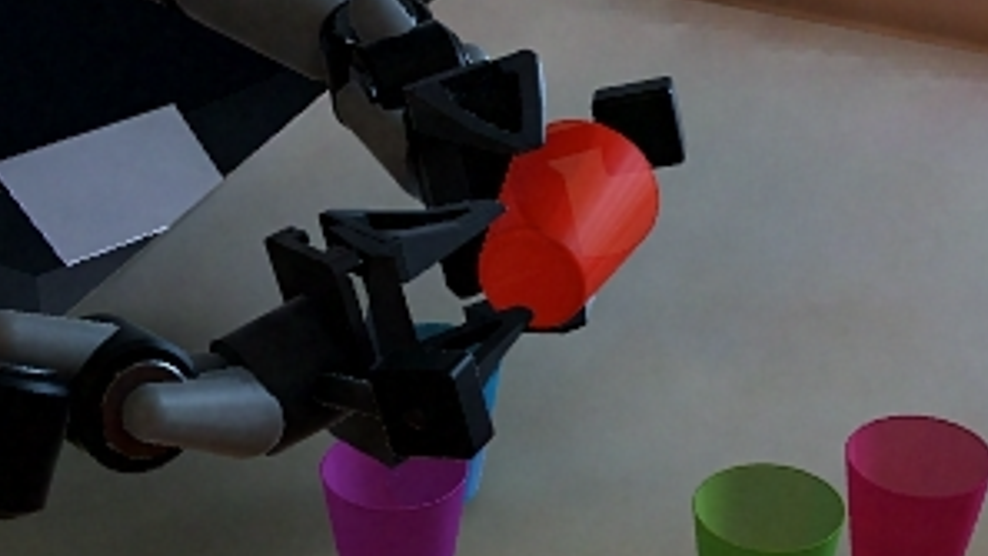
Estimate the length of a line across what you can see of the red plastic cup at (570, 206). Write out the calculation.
True size: about 10.4 cm
Edges: (487, 299), (629, 143)
Apparent size = sqrt((629 - 487)^2 + (299 - 143)^2) = 211 px
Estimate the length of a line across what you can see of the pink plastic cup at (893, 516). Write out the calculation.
True size: about 6.6 cm
Edges: (848, 516), (978, 516)
Apparent size = 978 - 848 = 130 px
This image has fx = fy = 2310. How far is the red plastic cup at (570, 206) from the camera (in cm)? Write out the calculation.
Depth = focal length * true size / apparent size = 2310 * 10.4 / 211 = 113.9 cm
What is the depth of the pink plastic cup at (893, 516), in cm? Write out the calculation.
Depth = focal length * true size / apparent size = 2310 * 6.6 / 130 = 117.3 cm
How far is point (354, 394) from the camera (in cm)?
96.8
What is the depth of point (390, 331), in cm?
99.8
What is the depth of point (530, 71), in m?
1.102
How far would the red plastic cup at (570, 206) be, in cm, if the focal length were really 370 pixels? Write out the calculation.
Depth = focal length * true size / apparent size = 370 * 10.4 / 211 = 18.2 cm
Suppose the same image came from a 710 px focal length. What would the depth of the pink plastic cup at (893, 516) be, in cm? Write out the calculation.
Depth = focal length * true size / apparent size = 710 * 6.6 / 130 = 36.0 cm
